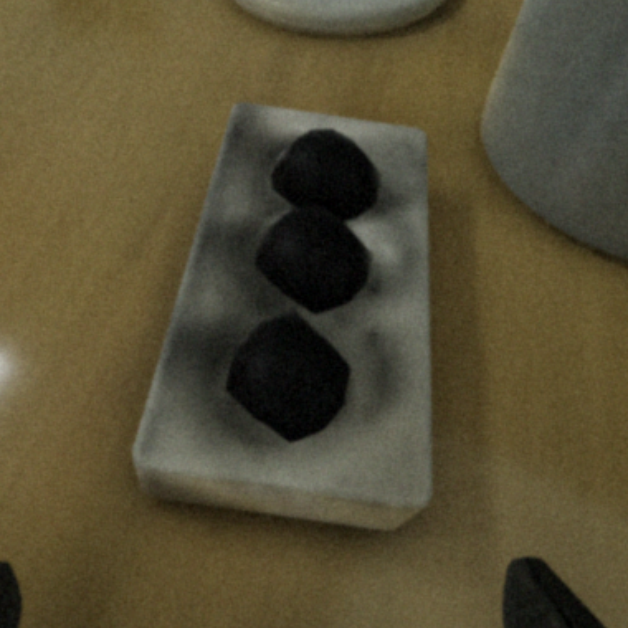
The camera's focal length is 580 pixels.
(1) Can you estimate how wide the white rectangular block actually is in millimeters?
Solution: 79 millimeters
